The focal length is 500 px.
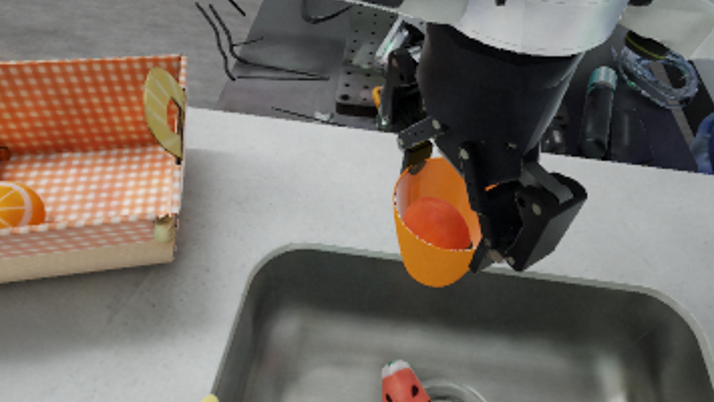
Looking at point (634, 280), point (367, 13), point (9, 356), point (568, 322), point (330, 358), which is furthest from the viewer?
point (367, 13)

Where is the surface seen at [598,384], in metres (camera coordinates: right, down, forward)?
(0.255, 0.193, 0.518)

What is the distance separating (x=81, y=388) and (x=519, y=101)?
349 millimetres

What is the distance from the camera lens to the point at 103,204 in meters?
0.453

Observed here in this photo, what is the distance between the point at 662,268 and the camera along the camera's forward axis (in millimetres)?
435

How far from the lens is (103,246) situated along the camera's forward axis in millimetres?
371

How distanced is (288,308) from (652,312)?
0.358 meters

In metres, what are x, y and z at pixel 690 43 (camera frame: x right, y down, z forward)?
(0.149, -0.071, 0.208)

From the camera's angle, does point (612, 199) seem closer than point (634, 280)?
No

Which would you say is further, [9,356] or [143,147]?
[143,147]

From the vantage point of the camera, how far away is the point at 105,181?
46.8 centimetres

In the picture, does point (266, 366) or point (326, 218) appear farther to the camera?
point (266, 366)

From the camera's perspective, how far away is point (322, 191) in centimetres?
47.8

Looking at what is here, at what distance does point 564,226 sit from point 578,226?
23.7 centimetres

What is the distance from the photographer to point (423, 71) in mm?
235

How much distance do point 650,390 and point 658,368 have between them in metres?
0.027

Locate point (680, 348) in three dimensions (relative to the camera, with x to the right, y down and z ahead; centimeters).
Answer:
(29.1, 13.2, 43.3)

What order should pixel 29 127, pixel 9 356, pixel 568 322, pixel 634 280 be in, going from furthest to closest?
pixel 568 322
pixel 29 127
pixel 634 280
pixel 9 356

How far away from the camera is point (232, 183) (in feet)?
1.578

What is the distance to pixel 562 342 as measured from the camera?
1.736 feet

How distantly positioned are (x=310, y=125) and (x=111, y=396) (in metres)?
0.298

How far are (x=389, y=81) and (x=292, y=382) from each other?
1.125 feet

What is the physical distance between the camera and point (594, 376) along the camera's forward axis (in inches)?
20.56
